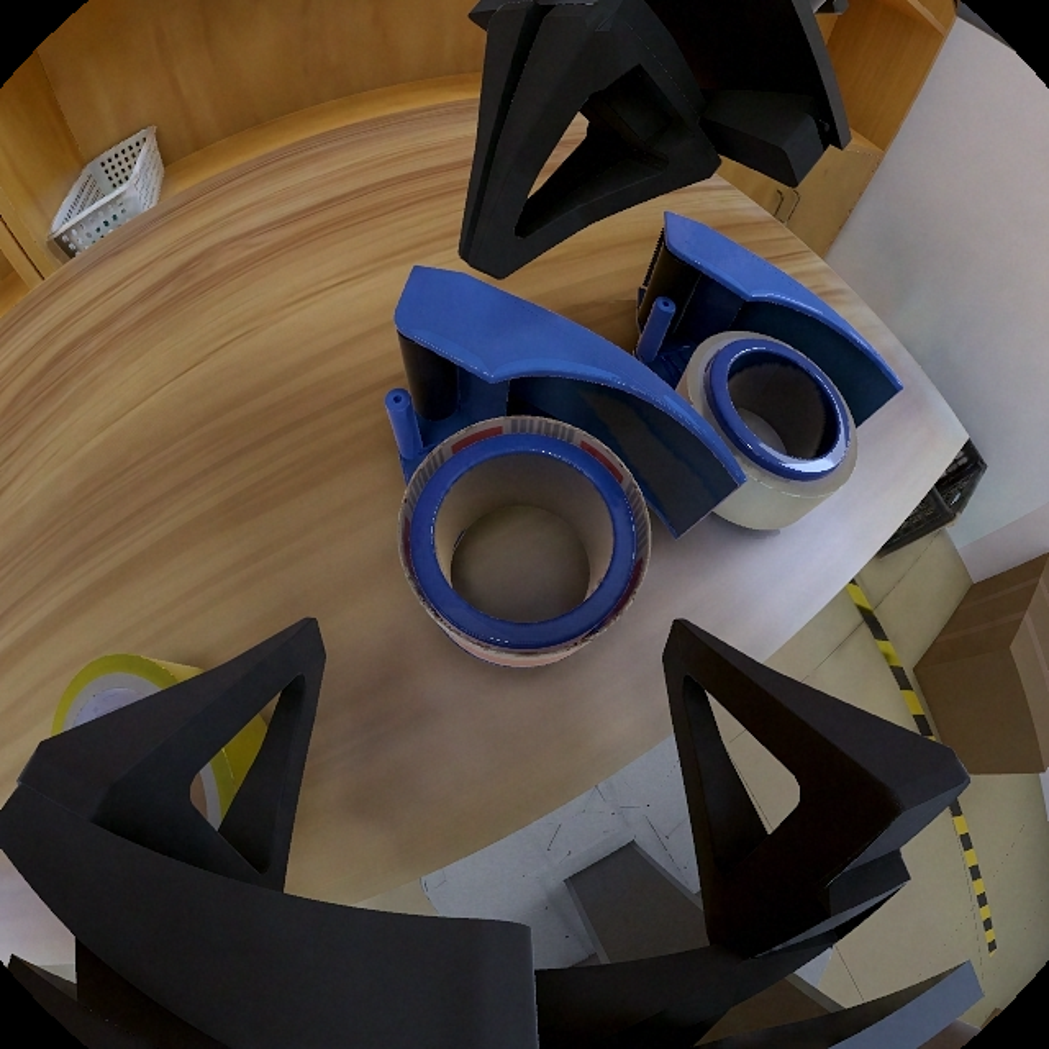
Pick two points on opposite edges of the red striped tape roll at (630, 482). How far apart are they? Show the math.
Actual size ≈ 8.7 cm
Edge pixels: (426, 609), (622, 462)
Size in pixels = √((622 − 426)² + (609 − 462)²) = 245 px
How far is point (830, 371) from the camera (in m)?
0.209
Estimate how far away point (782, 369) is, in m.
0.194
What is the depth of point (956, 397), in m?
0.912
